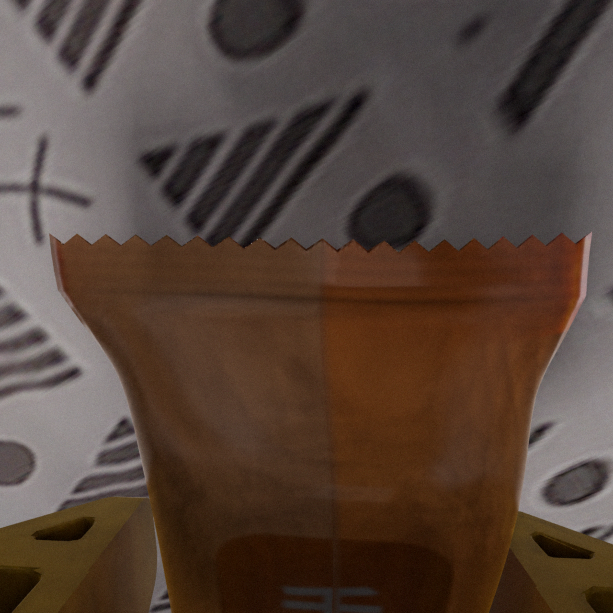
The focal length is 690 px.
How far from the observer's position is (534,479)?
0.17m

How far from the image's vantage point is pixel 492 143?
0.432 feet

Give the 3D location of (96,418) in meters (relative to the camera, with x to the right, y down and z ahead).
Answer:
(-0.051, 0.028, 0.169)

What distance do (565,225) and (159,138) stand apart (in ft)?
0.27

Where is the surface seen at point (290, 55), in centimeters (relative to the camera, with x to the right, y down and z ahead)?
(-0.3, -4.5, 12.3)

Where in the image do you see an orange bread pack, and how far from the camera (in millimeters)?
[359, 409], 58 millimeters

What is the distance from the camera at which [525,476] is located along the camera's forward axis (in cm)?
17.4

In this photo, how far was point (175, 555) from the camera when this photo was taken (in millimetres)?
66

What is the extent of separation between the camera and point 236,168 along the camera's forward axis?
0.14 meters

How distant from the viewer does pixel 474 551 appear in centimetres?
6.0

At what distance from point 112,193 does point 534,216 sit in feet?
0.28

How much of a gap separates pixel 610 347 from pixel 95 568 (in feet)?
0.41

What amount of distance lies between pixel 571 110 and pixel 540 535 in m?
0.08

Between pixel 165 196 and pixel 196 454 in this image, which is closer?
pixel 196 454

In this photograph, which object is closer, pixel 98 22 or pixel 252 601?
pixel 252 601

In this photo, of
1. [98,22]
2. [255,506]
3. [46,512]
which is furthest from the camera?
[46,512]

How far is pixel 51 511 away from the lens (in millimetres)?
186

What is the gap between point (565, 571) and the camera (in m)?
0.07
